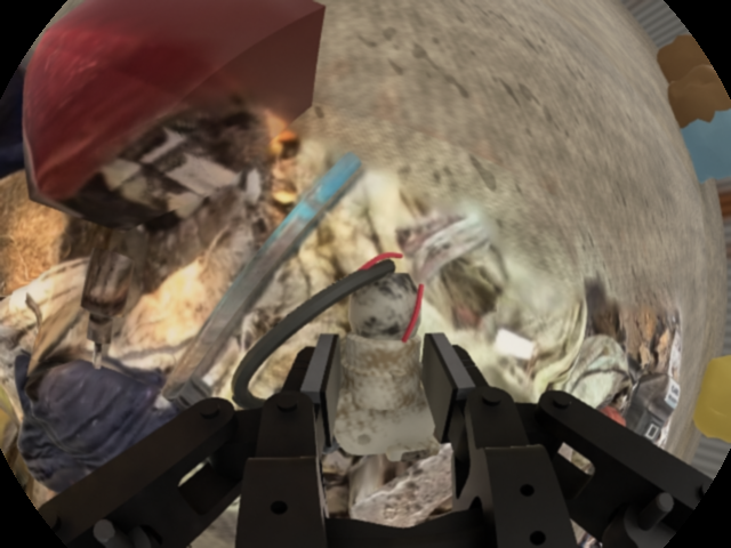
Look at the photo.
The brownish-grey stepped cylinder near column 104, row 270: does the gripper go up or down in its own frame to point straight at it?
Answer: up
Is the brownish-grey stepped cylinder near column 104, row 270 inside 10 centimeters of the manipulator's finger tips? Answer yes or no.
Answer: no
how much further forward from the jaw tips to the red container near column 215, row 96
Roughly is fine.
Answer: approx. 0.04 meters
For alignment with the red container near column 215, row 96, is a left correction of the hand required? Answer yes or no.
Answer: yes
